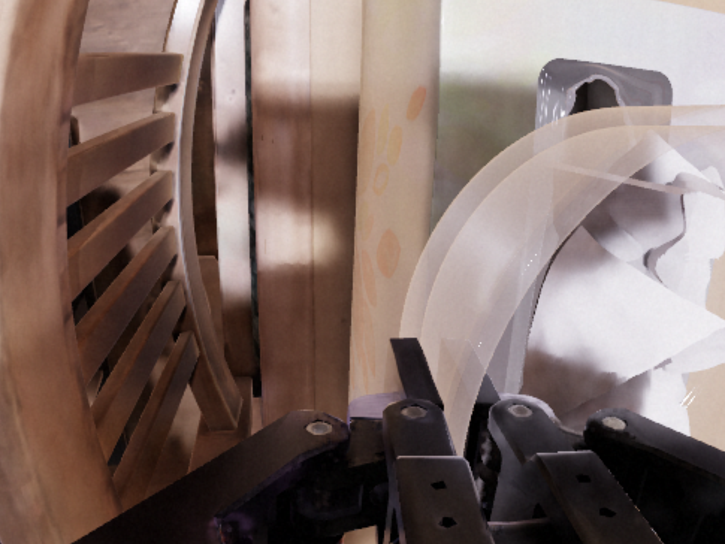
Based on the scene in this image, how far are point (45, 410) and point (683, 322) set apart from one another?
234 millimetres

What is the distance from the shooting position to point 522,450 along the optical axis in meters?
0.113

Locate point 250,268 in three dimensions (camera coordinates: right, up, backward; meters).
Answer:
(-0.108, 0.004, -0.655)

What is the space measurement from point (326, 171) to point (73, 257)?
0.127 m

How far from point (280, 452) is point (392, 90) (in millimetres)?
178

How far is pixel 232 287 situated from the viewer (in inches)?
26.09

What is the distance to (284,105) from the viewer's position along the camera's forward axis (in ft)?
1.017

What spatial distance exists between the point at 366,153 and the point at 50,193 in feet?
0.454

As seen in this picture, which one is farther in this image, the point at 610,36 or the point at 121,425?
the point at 121,425

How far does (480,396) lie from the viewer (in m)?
0.139

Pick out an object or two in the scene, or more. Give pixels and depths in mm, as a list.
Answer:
- wooden chair [68, 487]: 267 mm

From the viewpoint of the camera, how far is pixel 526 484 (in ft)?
0.351

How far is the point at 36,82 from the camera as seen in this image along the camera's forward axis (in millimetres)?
219

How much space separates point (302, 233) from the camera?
0.330 metres

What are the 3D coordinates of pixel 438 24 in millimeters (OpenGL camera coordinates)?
(24, 75, -197)

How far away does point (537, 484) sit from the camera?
102mm
